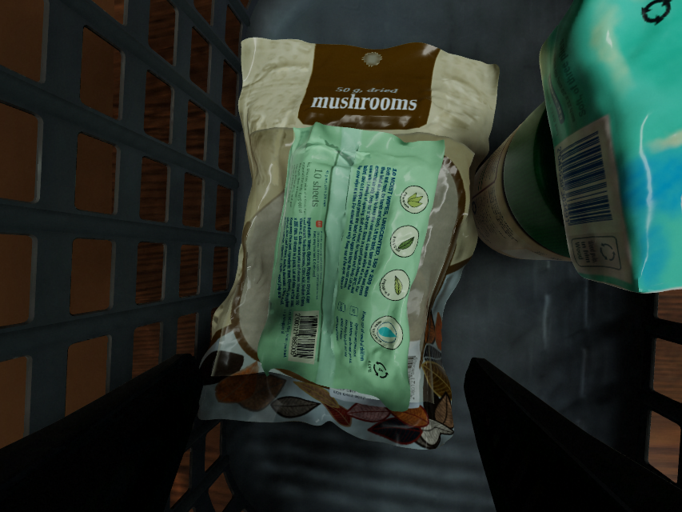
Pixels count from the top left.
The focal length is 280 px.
Work out how far the spot at pixel column 352, row 430 is from the camera's viewpoint. Answer: around 0.151m
Guess how far the spot at pixel column 573, row 425 is from the lens. Answer: around 0.056m
From where the camera is, is the spot at pixel column 313, row 106 the more distant one compared to the spot at pixel column 124, row 37? Answer: yes
Say how far the spot at pixel column 618, row 122 is from the spot at pixel column 118, row 390. Answer: around 0.133m
Which is farther away in this picture, the spot at pixel column 618, row 122 or the spot at pixel column 93, row 269? Answer: the spot at pixel column 93, row 269
If I'm looking through this camera, how far away is the spot at pixel column 118, row 390? Answer: around 0.069m
What distance separates the spot at pixel column 124, row 37 from the spot at pixel column 573, row 425? Answer: around 0.183m
